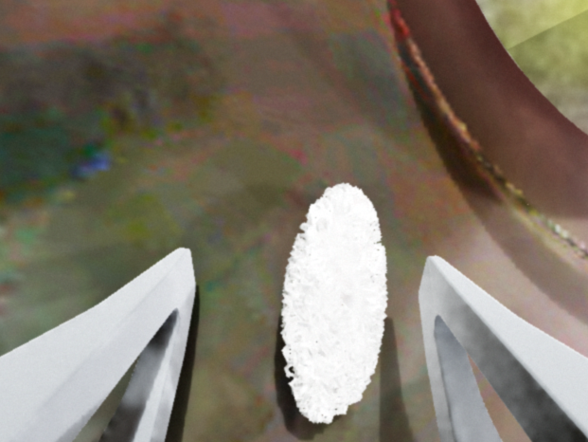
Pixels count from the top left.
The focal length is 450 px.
**Identify the one closer to the camera: the surface at [346, 331] or the surface at [518, 137].**
The surface at [346, 331]

**Tell me how far into the scene the surface at [531, 394] sits, measured from the camera.**
6.3 centimeters

**Where along the depth axis is the surface at [173, 9], counting from the camera?**
14.1 centimeters

**Please report the distance between the lens and the surface at [420, 42].**
17.4 centimeters

**How far back from the lens is the surface at [121, 9]?**
13.6 centimeters

**Distance between the surface at [173, 9] and the surface at [121, 9] please**
1.5 centimeters

**Distance of the surface at [342, 431] from camera < 7 centimeters? Return a boolean.**
False

**distance the surface at [518, 137] and the surface at [531, 394]**
15.0 centimeters

